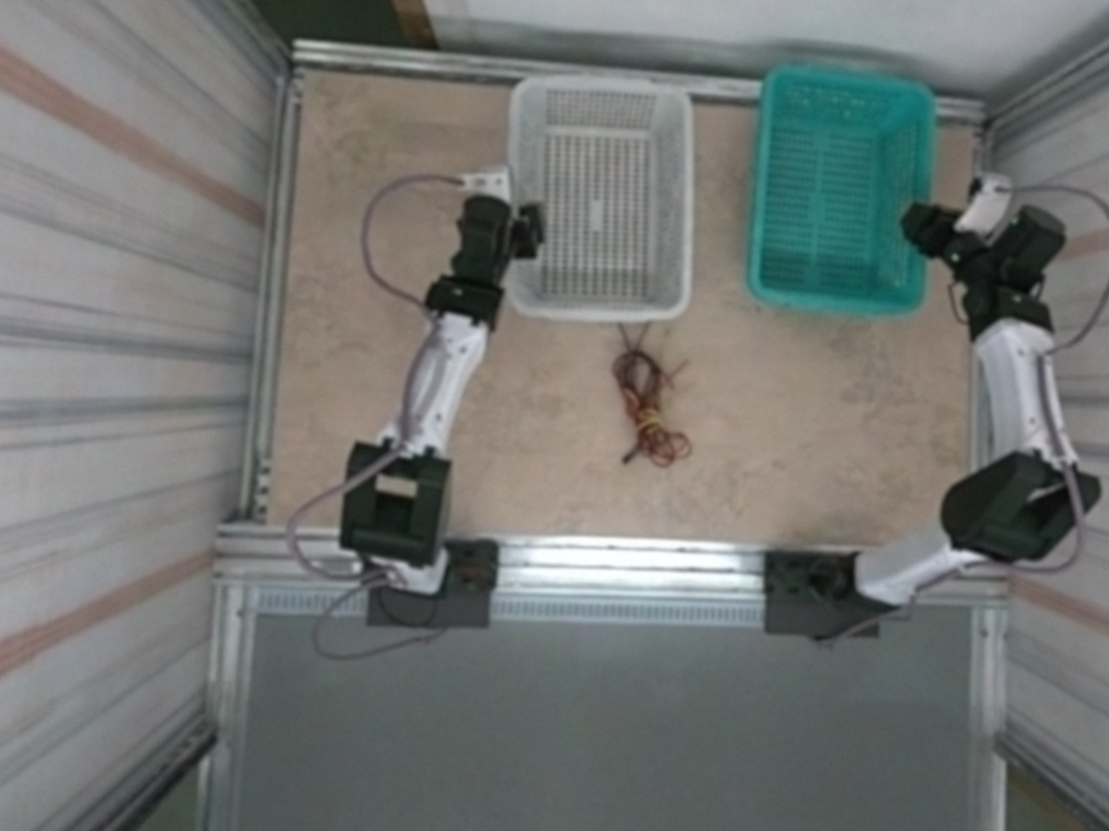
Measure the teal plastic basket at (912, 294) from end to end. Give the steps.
Physical size ~ 35.8 cm
Opposite edges: (834, 310), (853, 71)
Size in the image = sqrt((853 - 834)**2 + (310 - 71)**2) = 240 px
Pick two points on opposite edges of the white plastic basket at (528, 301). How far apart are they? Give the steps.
Physical size ~ 35.8 cm
Opposite edges: (598, 321), (601, 77)
Size in the image = sqrt((601 - 598)**2 + (321 - 77)**2) = 244 px
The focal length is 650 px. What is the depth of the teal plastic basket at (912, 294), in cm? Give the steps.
Depth = focal length * physical size / size in the image = 650 * 35.8 / 240 = 97.0 cm
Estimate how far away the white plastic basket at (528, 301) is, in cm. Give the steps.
Depth = focal length * physical size / size in the image = 650 * 35.8 / 244 = 95.4 cm
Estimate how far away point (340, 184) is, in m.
1.01
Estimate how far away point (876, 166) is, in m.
1.06
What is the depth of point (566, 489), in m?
1.01
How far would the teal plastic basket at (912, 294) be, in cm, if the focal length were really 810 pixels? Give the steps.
Depth = focal length * physical size / size in the image = 810 * 35.8 / 240 = 120.8 cm
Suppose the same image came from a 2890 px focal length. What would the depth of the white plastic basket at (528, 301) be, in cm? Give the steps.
Depth = focal length * physical size / size in the image = 2890 * 35.8 / 244 = 424.0 cm
